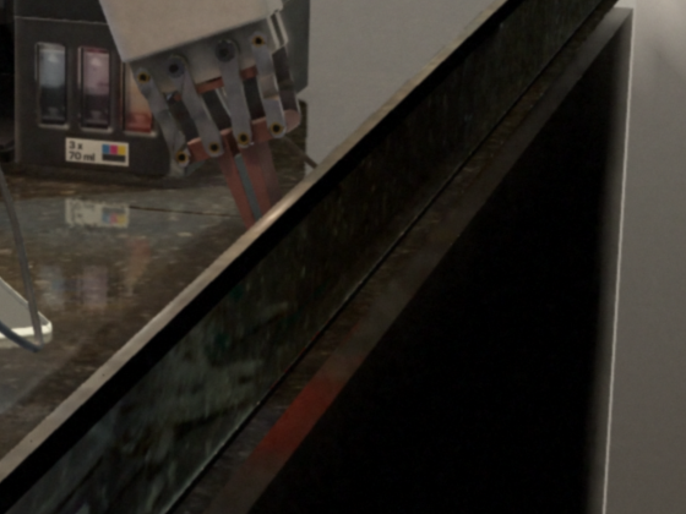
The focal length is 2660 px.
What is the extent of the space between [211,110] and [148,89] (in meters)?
0.039

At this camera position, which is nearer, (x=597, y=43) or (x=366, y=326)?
(x=366, y=326)

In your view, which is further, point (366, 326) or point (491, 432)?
point (491, 432)

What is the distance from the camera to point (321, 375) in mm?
1470

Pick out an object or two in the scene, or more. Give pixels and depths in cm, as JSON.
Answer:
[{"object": "dark grey cord", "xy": [7, 332], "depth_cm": 107.8}]

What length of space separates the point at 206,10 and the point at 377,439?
13.17 inches

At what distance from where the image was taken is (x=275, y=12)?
1.351 meters

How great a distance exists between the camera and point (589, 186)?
7.913 ft

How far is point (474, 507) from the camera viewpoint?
76.06 inches

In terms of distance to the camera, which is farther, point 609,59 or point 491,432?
point 609,59

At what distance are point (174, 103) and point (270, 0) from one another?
0.084 m

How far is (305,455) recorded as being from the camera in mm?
1376

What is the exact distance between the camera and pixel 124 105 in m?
1.732

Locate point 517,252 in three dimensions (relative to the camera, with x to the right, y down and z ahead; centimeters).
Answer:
(13.3, -0.3, 202.3)

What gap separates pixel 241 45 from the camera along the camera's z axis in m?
1.343

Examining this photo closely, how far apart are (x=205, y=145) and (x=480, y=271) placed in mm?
539

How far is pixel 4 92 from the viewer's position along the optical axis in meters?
1.910

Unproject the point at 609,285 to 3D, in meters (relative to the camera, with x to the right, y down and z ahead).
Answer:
(0.264, 0.029, 2.632)
